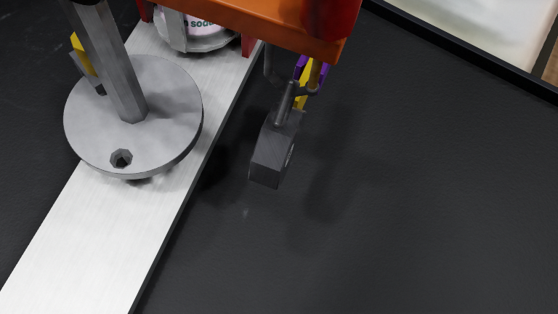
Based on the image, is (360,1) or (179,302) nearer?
(360,1)

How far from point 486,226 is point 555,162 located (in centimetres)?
7.2

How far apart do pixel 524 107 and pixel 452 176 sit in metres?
0.082

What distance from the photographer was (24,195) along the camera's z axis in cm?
28.3

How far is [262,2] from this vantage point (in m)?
0.141

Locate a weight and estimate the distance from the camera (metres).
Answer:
(267, 153), 0.193 metres

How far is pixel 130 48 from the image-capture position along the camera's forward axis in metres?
0.315

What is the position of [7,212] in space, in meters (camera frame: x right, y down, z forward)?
(-0.162, 0.033, 0.278)

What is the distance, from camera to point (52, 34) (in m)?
0.331

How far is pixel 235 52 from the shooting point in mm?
319

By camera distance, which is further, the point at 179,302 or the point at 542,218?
the point at 542,218

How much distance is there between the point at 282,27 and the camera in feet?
0.459

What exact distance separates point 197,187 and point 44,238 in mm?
90

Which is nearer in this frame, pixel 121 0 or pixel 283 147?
pixel 283 147

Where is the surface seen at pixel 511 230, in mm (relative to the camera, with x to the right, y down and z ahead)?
(146, 46, 293)

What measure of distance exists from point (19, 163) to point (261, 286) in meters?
0.168

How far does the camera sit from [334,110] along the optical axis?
32.0cm

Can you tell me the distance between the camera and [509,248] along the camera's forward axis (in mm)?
288
